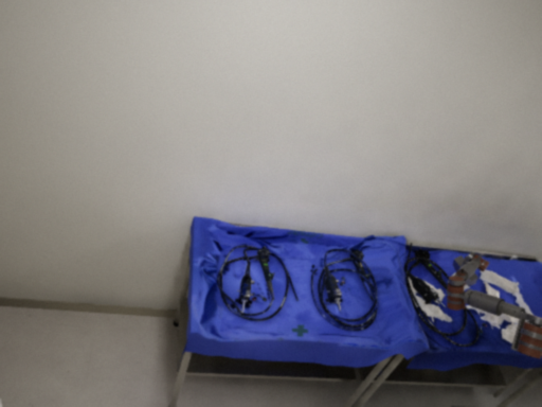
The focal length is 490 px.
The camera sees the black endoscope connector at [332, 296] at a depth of 2.3 m.
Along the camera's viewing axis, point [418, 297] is 2.5 m out.
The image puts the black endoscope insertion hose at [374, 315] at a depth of 2.4 m.
